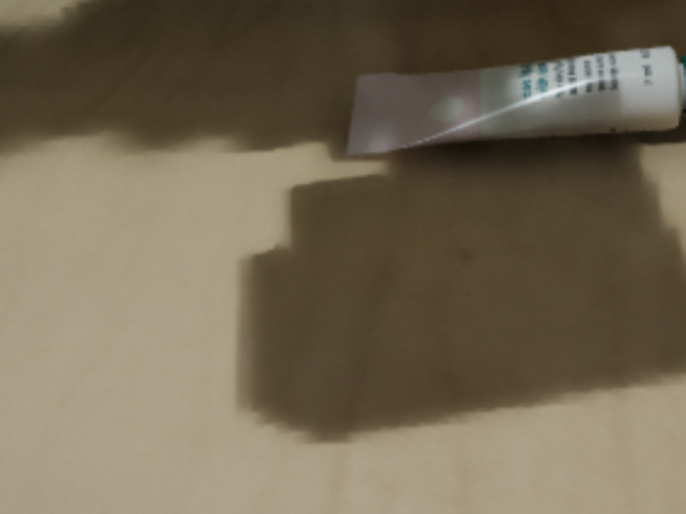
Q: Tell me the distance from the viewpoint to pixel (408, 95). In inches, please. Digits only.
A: 8.3
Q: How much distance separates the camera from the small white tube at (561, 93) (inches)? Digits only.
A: 7.7
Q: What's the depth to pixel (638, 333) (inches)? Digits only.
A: 6.3
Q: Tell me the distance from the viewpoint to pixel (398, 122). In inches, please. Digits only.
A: 8.1
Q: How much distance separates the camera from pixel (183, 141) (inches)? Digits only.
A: 8.5
